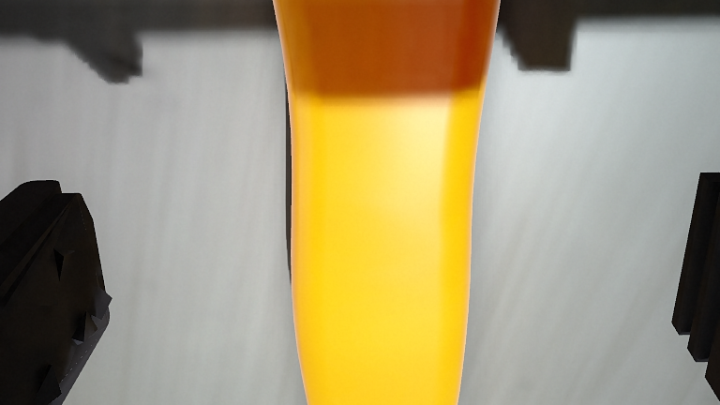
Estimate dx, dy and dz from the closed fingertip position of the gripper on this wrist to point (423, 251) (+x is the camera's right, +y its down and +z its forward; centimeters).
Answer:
(0.6, 0.2, 3.1)

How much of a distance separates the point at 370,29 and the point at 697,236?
0.142 ft

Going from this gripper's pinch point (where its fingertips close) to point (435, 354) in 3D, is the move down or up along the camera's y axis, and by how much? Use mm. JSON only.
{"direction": "down", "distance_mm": 18}

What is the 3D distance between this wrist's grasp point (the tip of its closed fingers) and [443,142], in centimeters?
2.8

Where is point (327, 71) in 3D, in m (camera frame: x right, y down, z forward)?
(-0.004, -0.016, 0.088)

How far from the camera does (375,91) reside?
8.9 centimetres

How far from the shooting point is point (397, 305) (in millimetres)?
103

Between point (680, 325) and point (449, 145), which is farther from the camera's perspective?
point (449, 145)

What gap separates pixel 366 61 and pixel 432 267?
0.101 ft

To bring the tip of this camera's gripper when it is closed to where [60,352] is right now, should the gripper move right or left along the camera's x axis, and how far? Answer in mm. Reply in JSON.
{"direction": "left", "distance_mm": 28}

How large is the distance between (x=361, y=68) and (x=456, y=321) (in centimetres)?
4.1

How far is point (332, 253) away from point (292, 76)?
0.025 m

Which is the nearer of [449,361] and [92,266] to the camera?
[92,266]

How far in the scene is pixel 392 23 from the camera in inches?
3.33

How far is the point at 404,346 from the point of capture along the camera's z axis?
0.106 m

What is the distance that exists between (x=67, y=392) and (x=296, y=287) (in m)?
0.047

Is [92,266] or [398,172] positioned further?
[398,172]

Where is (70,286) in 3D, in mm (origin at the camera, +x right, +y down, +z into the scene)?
(-25, 7, 63)

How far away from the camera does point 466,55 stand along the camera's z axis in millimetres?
87

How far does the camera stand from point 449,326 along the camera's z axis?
105mm

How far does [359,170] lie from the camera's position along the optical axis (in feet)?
0.307

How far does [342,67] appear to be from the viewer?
3.44 inches

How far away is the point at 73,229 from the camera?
6.3cm

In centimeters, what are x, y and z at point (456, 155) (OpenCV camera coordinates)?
(1.3, -0.6, 9.3)
